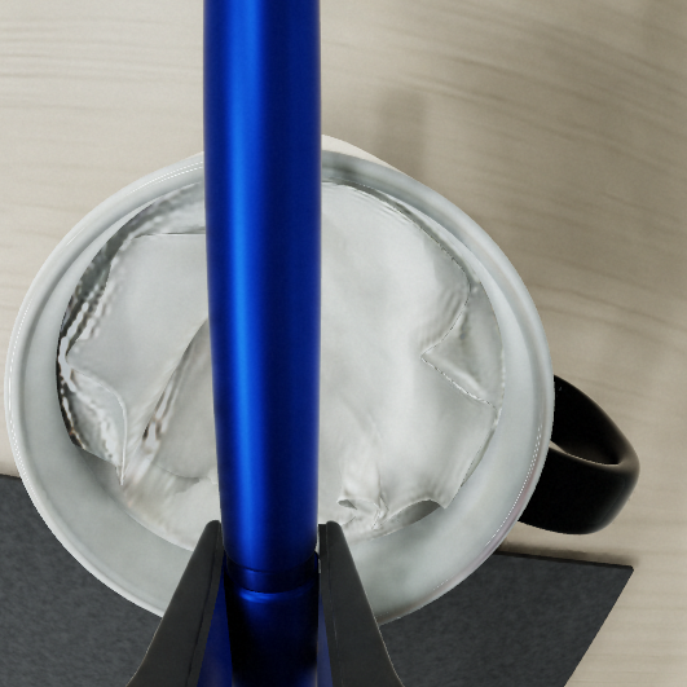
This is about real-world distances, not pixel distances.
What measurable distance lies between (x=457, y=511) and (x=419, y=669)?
0.146 meters

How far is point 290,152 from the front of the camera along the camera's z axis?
0.060 m

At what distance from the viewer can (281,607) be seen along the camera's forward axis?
0.259ft

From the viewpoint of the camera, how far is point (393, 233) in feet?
0.342

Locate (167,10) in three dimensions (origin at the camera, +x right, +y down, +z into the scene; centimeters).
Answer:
(-4.2, -8.4, 15.2)

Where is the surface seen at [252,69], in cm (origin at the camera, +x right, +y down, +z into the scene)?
(-0.8, -2.4, 5.6)

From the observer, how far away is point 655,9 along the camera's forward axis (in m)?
0.156

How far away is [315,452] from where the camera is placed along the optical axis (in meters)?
0.075

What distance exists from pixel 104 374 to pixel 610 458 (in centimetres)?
9.8

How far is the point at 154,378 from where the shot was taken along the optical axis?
111 mm

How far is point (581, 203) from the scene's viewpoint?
0.577 ft

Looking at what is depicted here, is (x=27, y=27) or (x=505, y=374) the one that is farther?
(x=27, y=27)

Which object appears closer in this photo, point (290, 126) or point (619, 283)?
point (290, 126)

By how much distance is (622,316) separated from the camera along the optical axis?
18.8cm

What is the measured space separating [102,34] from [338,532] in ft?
0.447

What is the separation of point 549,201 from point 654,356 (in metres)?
0.060

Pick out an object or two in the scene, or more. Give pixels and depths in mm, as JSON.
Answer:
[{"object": "white mug", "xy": [479, 523], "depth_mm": 109}, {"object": "blue pen", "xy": [267, 518], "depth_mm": 74}]
